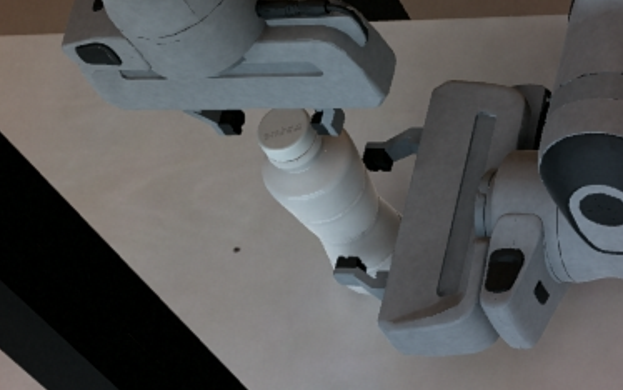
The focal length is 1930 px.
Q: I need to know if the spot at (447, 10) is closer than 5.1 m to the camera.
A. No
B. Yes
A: B. Yes
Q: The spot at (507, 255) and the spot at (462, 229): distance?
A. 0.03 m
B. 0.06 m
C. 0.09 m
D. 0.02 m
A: B. 0.06 m
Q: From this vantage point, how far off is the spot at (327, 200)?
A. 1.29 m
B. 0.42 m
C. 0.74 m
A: A. 1.29 m
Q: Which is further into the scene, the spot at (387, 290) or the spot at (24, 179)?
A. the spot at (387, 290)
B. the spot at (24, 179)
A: A. the spot at (387, 290)
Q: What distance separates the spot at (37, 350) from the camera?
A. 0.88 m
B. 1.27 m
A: A. 0.88 m
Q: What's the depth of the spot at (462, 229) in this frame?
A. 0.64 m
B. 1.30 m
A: B. 1.30 m
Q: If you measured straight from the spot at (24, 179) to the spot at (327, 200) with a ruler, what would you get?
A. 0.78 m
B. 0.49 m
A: B. 0.49 m
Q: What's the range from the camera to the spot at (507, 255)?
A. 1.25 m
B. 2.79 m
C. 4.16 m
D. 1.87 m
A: A. 1.25 m
